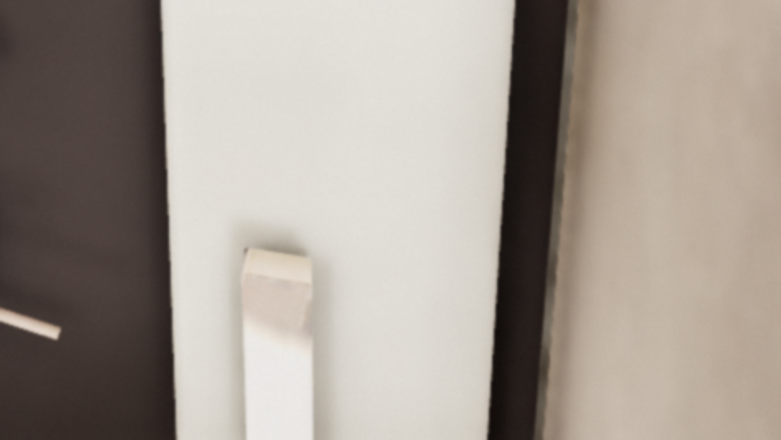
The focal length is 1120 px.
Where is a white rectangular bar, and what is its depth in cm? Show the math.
Pixel: (283, 371)
Endpoints: (242, 344), (311, 343)
Size in the image = sqrt((311 - 242)**2 + (344 - 343)**2) = 69 px
Real size ~ 1.4 cm
Depth = focal length * real size / size in the image = 1120 * 1.4 / 69 = 22.7 cm
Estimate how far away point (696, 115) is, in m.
0.18
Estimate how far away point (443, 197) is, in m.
0.23
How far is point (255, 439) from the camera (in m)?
0.24
